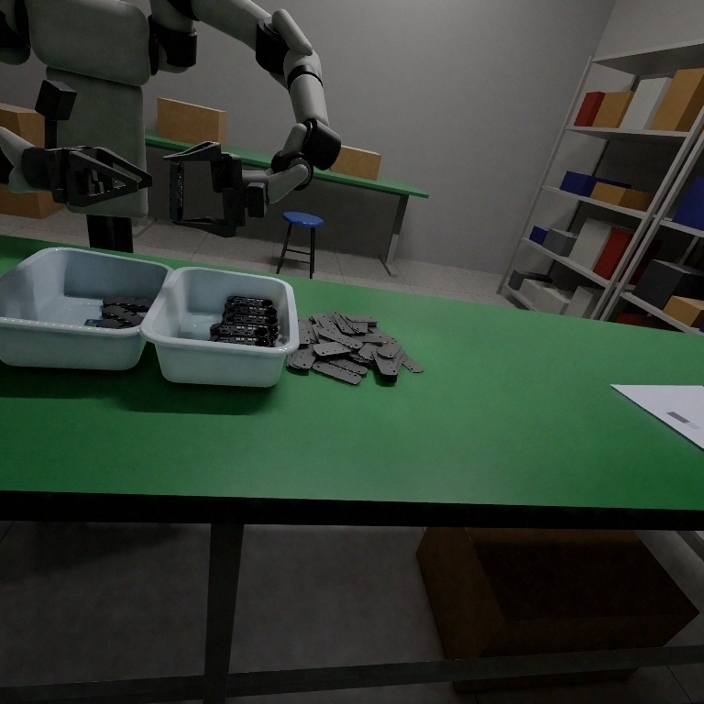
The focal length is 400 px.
depth of the black housing at (224,328):
23.8 inches
Euclidean the white paper sheet at (684,409)–the black housing at (224,328):
35.8 inches
est. distance the cover plate at (338,373) to the point at (432,594):
32.5 inches
the point at (432,594) depth from viewpoint:
44.6 inches
the white paper sheet at (684,409) camera distance:
32.5 inches
